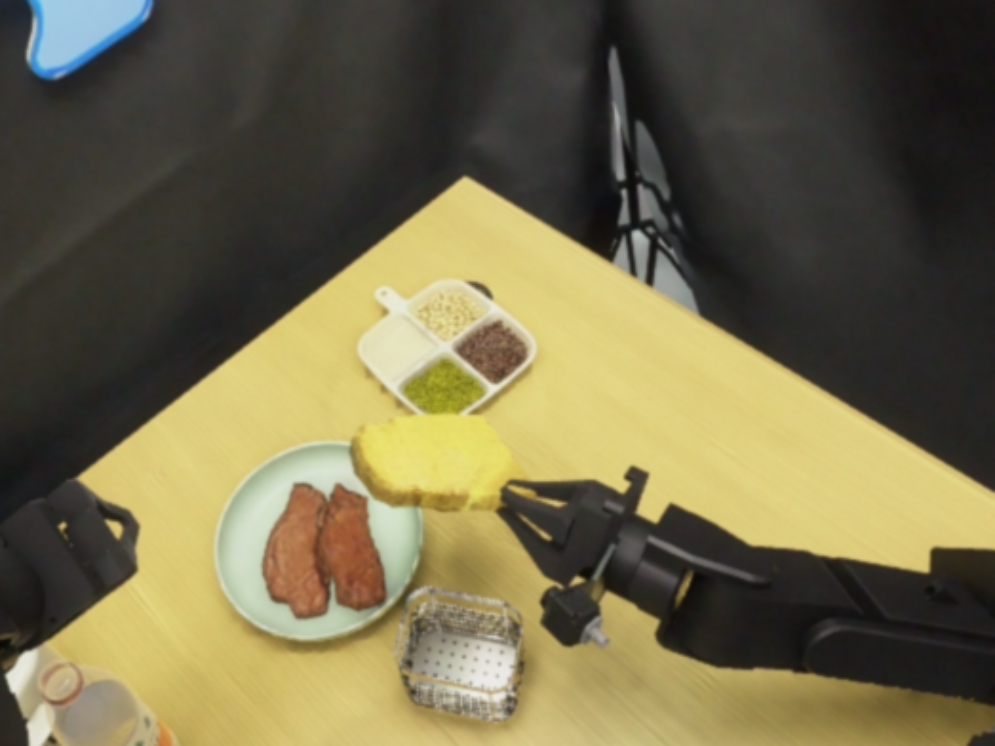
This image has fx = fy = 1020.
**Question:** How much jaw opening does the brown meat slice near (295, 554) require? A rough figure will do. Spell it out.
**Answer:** Five centimetres.

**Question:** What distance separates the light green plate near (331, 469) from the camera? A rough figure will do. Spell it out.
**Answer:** One hundred six centimetres.

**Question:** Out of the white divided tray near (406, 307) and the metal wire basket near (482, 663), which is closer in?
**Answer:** The metal wire basket.

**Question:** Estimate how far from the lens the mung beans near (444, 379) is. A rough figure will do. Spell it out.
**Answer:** One hundred eleven centimetres.

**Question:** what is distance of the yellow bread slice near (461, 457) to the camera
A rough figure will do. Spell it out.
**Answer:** Seventy-six centimetres.

